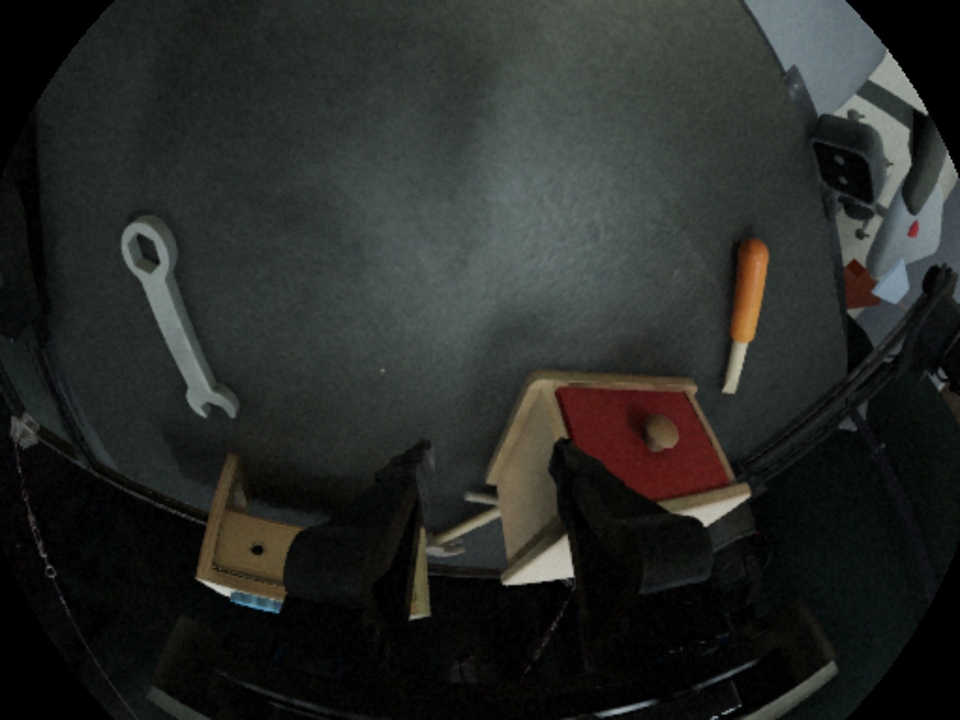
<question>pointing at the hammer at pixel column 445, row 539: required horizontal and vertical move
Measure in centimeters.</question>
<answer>4.9 left; 28.2 down</answer>
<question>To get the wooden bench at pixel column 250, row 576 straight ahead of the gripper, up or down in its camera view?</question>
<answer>down</answer>
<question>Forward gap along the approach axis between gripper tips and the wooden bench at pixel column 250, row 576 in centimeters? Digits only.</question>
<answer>1.4</answer>
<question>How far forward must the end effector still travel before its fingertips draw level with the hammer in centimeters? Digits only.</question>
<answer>18.4</answer>
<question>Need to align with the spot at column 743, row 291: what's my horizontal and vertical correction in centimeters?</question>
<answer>16.0 right; 5.8 up</answer>
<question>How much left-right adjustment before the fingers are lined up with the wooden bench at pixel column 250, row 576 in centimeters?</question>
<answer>19.4 left</answer>
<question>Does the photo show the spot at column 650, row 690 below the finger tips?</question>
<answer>yes</answer>
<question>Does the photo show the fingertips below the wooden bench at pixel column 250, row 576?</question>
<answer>no</answer>
